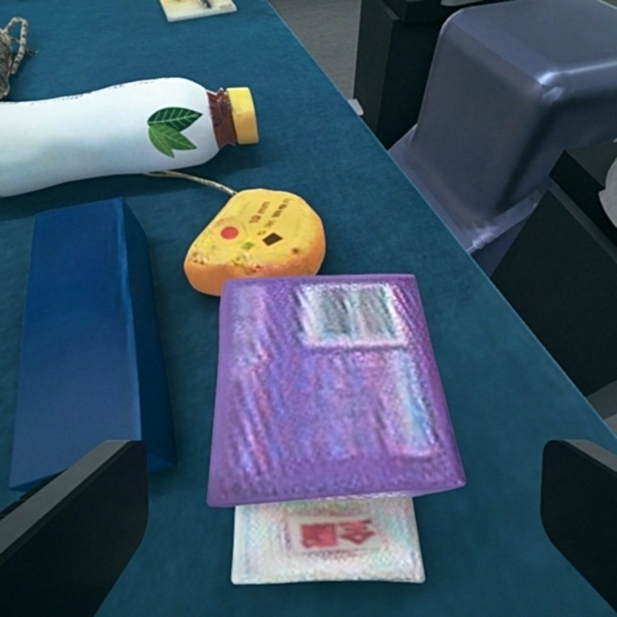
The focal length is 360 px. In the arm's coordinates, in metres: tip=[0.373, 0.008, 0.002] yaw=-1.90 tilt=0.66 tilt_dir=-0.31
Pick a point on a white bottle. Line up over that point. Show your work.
White bottle: pixel (66, 151)
Where the gripper would land: (339, 475)
Gap right in the image ~ -0.178 m
Gap up in the image ~ 0.215 m
Image right, in the arm's axes = (cos(yaw), sin(yaw)) = (cos(-1.90), sin(-1.90)) = (-0.323, -0.946)
Image up, in the arm's axes = (-sin(yaw), cos(yaw)) = (0.946, -0.323)
Move = gap right * image right + gap up * image up = -0.178 * (-0.323, -0.946) + 0.215 * (0.946, -0.323) = (0.261, 0.099) m
Goal = tip + move = (0.373, 0.008) + (0.261, 0.099) = (0.634, 0.107) m
Distance to move = sqrt(0.261**2 + 0.099**2) = 0.279 m
Lined up to begin with (within 0.02 m)? 0.279 >= 0.02, so no
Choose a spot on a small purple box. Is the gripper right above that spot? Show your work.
Small purple box: pixel (300, 424)
Where the gripper would land: (339, 475)
Gap right in the image ~ -0.011 m
Gap up in the image ~ 0.013 m
Image right, in the arm's axes = (cos(yaw), sin(yaw)) = (cos(-1.90), sin(-1.90)) = (-0.323, -0.946)
Image up, in the arm's axes = (-sin(yaw), cos(yaw)) = (0.946, -0.323)
Move = gap right * image right + gap up * image up = -0.011 * (-0.323, -0.946) + 0.013 * (0.946, -0.323) = (0.016, 0.006) m
Goal = tip + move = (0.373, 0.008) + (0.016, 0.006) = (0.389, 0.014) m
Distance to move = sqrt(0.016**2 + 0.006**2) = 0.017 m
Lined up (within 0.02 m)? 0.017 < 0.02, so yes
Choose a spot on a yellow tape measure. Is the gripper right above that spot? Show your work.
Yellow tape measure: pixel (225, 248)
Where the gripper would land: (339, 475)
Gap right in the image ~ -0.056 m
Gap up in the image ~ 0.124 m
Image right, in the arm's axes = (cos(yaw), sin(yaw)) = (cos(-1.90), sin(-1.90)) = (-0.323, -0.946)
Image up, in the arm's axes = (-sin(yaw), cos(yaw)) = (0.946, -0.323)
Move = gap right * image right + gap up * image up = -0.056 * (-0.323, -0.946) + 0.124 * (0.946, -0.323) = (0.135, 0.013) m
Goal = tip + move = (0.373, 0.008) + (0.135, 0.013) = (0.508, 0.021) m
Distance to move = sqrt(0.135**2 + 0.013**2) = 0.136 m
Lined up (within 0.02 m)? 0.136 >= 0.02, so no
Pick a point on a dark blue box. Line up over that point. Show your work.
Dark blue box: pixel (107, 341)
Where the gripper would land: (339, 475)
Gap right in the image ~ -0.104 m
Gap up in the image ~ 0.065 m
Image right, in the arm's axes = (cos(yaw), sin(yaw)) = (cos(-1.90), sin(-1.90)) = (-0.323, -0.946)
Image up, in the arm's axes = (-sin(yaw), cos(yaw)) = (0.946, -0.323)
Move = gap right * image right + gap up * image up = -0.104 * (-0.323, -0.946) + 0.065 * (0.946, -0.323) = (0.095, 0.077) m
Goal = tip + move = (0.373, 0.008) + (0.095, 0.077) = (0.468, 0.085) m
Distance to move = sqrt(0.095**2 + 0.077**2) = 0.122 m
Lined up to begin with (within 0.02 m)? 0.122 >= 0.02, so no
